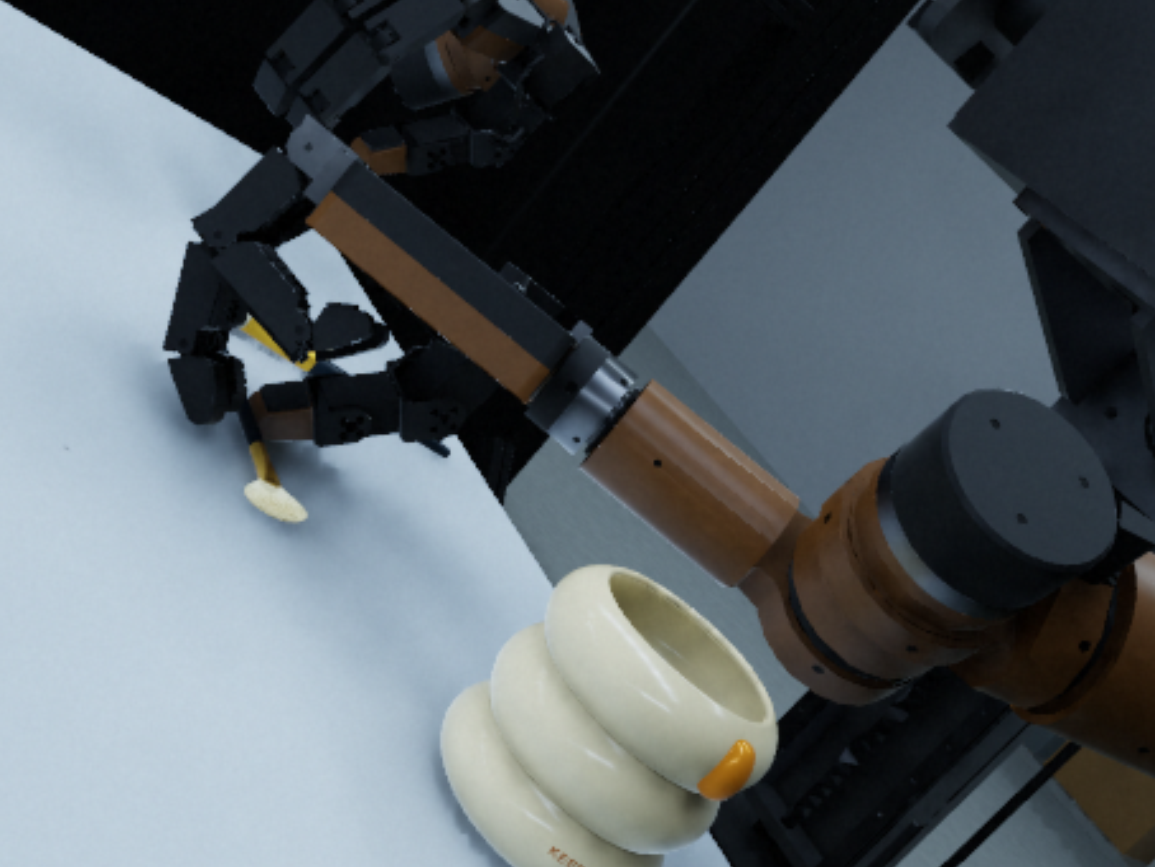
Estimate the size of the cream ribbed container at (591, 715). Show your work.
Actual span ≈ 10.2 cm
Opposite edges: (507, 641), (701, 834)
Span in the image = sqrt((701 - 507)^2 + (834 - 641)^2) = 274 px
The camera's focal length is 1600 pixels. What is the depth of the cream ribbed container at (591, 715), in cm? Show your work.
Distance from the camera = focal length * actual span / span in the image = 1600 * 10.2 / 274 = 59.6 cm
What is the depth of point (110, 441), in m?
0.660
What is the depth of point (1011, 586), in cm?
58.5
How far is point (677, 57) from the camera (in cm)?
251.2
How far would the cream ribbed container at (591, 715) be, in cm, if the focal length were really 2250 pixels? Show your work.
Distance from the camera = focal length * actual span / span in the image = 2250 * 10.2 / 274 = 83.8 cm
